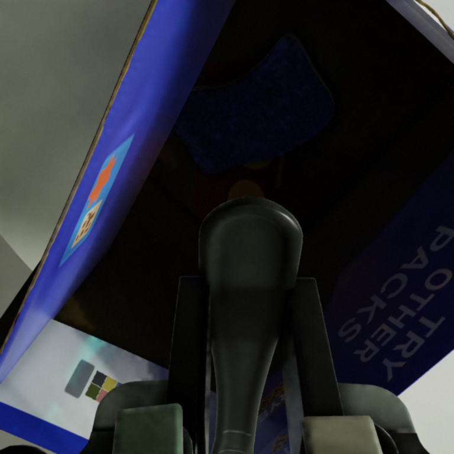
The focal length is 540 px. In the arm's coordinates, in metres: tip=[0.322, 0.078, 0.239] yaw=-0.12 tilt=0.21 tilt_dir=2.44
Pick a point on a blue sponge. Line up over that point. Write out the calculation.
Blue sponge: pixel (235, 128)
Going straight down, the gripper lands at: (306, 64)
Offset right in the image ≈ -0.049 m
Offset up in the image ≈ -0.047 m
Image right, in the arm's axes = (cos(yaw), sin(yaw)) = (cos(-0.12), sin(-0.12)) = (0.993, -0.120)
Image up, in the arm's axes = (-sin(yaw), cos(yaw)) = (0.120, 0.993)
Move = offset right × image right + offset up × image up = -0.049 × (0.993, -0.120) + (-0.047) × (0.120, 0.993) = (-0.054, -0.041) m
Target = tip + move = (0.322, 0.078) + (-0.054, -0.041) = (0.268, 0.037) m
Length of the move = √((-0.054)² + (-0.041)²) = 0.068 m
Lined up before the move (within 0.02 m)? 0.068 ≥ 0.02, so no
